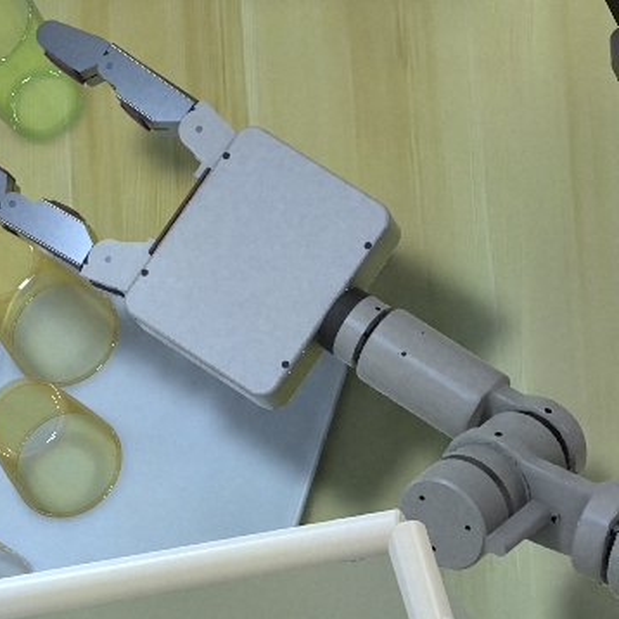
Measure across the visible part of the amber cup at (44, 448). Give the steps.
Real size: about 7.8 cm
Edges: (5, 475), (96, 414)
Apparent size = sqrt((96 - 5)^2 + (475 - 414)^2) = 110 px
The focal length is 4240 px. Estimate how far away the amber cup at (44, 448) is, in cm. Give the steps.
Distance = focal length * real size / apparent size = 4240 * 7.8 / 110 = 300.7 cm
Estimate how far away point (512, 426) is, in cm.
270.9
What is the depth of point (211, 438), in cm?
298.1
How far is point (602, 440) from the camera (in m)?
2.881
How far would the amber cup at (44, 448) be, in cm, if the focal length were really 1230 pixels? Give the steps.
Distance = focal length * real size / apparent size = 1230 * 7.8 / 110 = 87.2 cm
